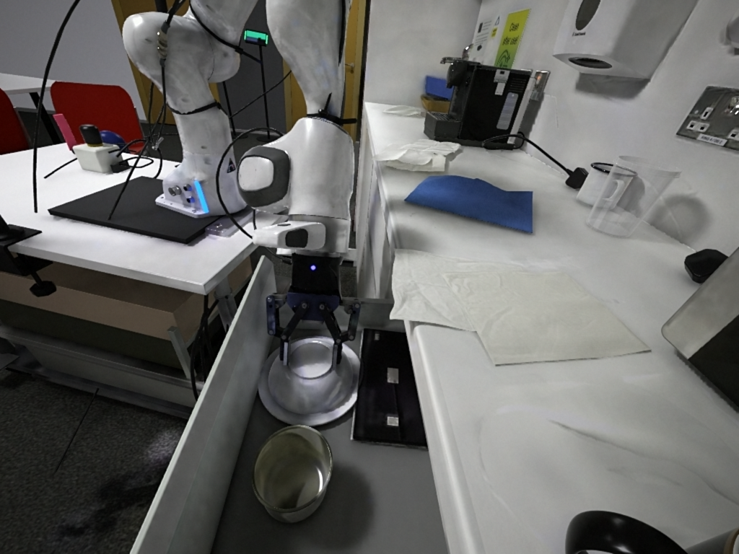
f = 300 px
### Quick one: depth of the point at (x=155, y=39)?
around 51.5 cm

### ok so the overhanging paper towel @ (x=417, y=290) and the blue cloth @ (x=498, y=202), which one is further away from the camera in this shot
the blue cloth

### Kindly provide the distance between the clear plastic container @ (x=620, y=210) and the white tissue sheet @ (x=564, y=319).
around 35.0 cm

### i need the depth for the cup @ (x=286, y=457)
around 38.8 cm

### the depth at the white tissue sheet @ (x=564, y=319)?
around 35.9 cm

### Report the depth value at the clear plastic container @ (x=620, y=210).
around 55.7 cm

### which one is more distant the point at (x=412, y=148) or the point at (x=79, y=214)
the point at (x=412, y=148)

### For this image, determine the depth of the black coffee machine @ (x=491, y=98).
around 101.3 cm

